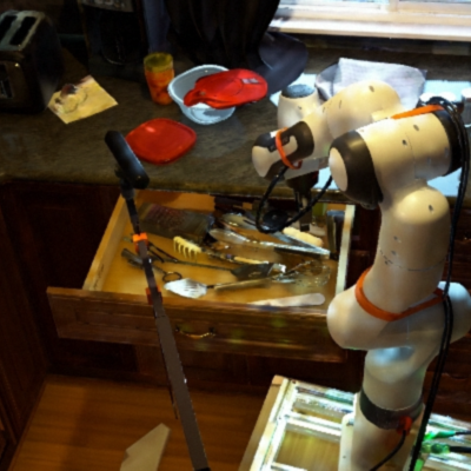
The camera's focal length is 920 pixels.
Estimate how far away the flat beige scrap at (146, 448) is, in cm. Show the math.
Real size ≈ 10.1 cm
Edges: (133, 443), (163, 455)
Size in the image = √((163 − 133)² + (455 − 443)²) = 32 px
Distance = focal length × real size / size in the image = 920 × 10.1 / 32 = 290.4 cm
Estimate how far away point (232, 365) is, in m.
2.726
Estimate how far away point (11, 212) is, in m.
2.422
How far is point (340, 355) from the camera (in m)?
2.048
